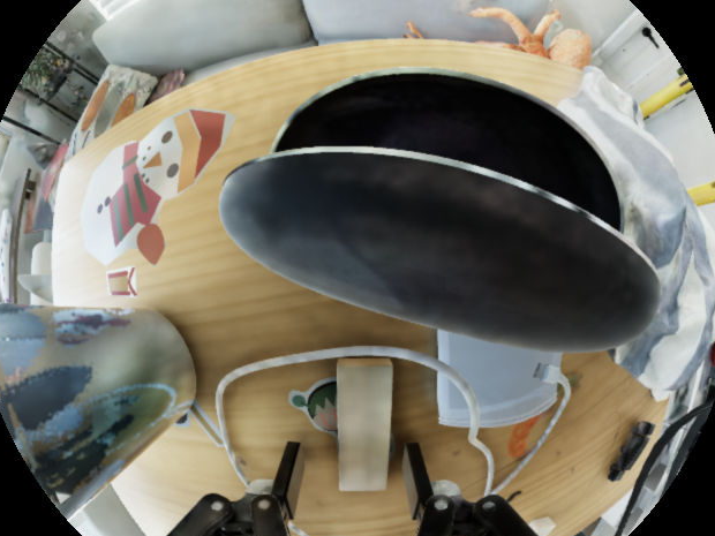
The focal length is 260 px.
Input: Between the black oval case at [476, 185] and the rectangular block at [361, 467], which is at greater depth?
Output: Probably the rectangular block.
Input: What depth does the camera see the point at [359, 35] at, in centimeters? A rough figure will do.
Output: Roughly 66 cm.
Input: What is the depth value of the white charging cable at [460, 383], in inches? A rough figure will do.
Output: Looks like 3 in.
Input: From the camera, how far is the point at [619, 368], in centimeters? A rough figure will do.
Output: 12 cm.
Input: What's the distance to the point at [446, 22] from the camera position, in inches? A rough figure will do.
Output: Its depth is about 22 in.
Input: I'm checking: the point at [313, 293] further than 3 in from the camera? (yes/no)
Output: Yes.
